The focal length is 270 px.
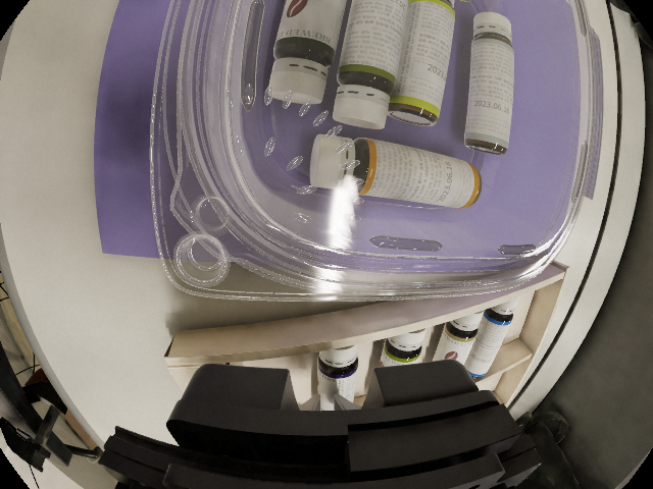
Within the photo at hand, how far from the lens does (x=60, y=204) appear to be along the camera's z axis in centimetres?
9.4

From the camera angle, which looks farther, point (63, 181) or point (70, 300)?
point (70, 300)

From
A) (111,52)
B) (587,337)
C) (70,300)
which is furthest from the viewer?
(587,337)

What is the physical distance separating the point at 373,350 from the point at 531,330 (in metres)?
0.161

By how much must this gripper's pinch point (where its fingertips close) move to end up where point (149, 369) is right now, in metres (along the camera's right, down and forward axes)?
(-0.123, -0.006, 0.000)

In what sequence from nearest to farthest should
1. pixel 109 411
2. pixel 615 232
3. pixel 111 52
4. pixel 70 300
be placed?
pixel 111 52 < pixel 70 300 < pixel 109 411 < pixel 615 232

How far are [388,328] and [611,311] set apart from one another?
1.542 feet

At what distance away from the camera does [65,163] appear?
0.287ft

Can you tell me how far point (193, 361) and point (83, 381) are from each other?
0.153 metres

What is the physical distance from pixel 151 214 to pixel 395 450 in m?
0.129

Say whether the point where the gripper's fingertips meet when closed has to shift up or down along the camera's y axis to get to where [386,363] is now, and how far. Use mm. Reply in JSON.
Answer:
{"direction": "up", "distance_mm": 21}

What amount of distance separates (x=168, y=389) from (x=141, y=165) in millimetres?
155

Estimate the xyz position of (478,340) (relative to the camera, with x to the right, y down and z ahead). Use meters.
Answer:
(0.112, 0.071, 0.165)

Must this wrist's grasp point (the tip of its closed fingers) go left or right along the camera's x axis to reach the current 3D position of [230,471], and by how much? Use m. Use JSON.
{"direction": "left", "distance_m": 0.016}

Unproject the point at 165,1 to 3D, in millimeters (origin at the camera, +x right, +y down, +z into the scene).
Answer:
(-76, -114, 70)

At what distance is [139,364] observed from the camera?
138mm

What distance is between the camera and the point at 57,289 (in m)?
0.108

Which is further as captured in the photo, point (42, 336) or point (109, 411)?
point (109, 411)

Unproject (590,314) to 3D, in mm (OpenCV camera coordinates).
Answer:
(415, 110, 259)

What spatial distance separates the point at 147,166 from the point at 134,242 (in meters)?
0.040

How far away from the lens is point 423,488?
22 mm

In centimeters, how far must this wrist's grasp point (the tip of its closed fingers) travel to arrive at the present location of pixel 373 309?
6.3

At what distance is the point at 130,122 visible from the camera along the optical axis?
89 millimetres

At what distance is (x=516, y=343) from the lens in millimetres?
197

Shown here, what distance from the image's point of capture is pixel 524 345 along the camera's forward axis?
0.192 m

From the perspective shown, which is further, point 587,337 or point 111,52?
point 587,337

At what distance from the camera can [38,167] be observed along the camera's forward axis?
8.2 centimetres
